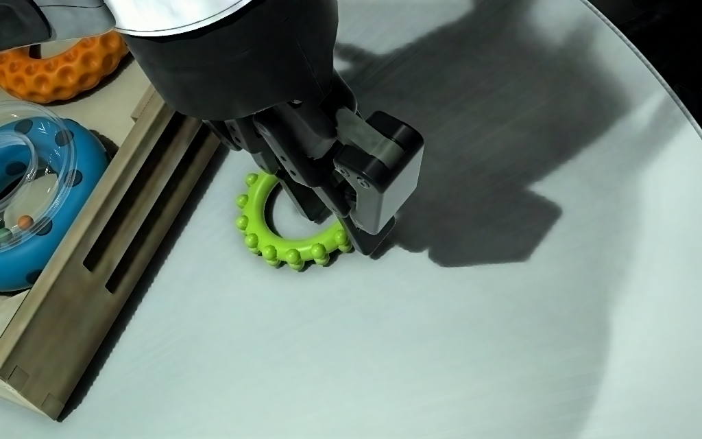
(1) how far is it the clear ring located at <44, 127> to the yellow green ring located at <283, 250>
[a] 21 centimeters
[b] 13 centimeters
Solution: b
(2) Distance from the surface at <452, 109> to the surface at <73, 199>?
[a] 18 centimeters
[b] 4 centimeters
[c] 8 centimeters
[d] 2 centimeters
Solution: a
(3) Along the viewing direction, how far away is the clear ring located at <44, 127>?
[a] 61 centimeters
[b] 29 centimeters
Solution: a
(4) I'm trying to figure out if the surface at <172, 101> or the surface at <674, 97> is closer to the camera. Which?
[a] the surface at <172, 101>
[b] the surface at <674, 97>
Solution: a
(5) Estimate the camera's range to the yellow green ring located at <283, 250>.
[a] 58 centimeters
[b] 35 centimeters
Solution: a
